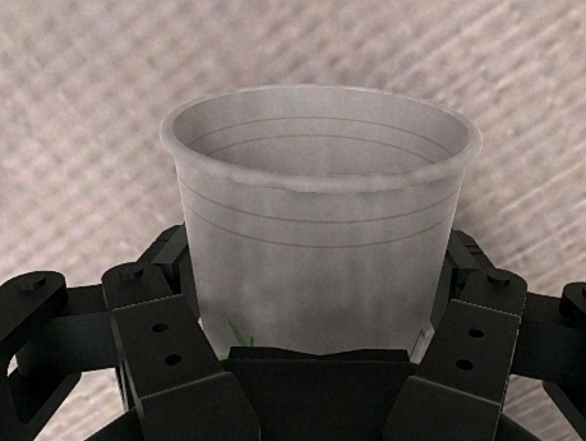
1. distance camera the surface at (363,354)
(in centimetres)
8.8 cm
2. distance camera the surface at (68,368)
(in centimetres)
10.9 cm
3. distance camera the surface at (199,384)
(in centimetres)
6.8 cm
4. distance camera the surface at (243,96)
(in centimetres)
13.2 cm
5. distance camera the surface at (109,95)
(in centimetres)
21.2 cm
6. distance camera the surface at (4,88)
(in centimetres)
21.3 cm
